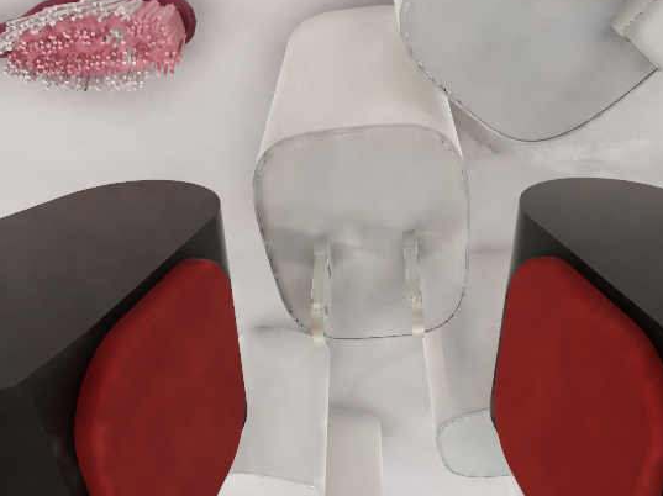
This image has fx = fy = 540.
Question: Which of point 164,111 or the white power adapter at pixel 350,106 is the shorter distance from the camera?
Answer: The white power adapter at pixel 350,106.

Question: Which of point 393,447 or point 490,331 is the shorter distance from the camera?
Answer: Point 490,331.

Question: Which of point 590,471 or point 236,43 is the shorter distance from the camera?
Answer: Point 590,471.

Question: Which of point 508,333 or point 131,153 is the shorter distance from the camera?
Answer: Point 508,333.

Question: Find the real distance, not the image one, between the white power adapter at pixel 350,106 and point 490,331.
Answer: 70 mm.

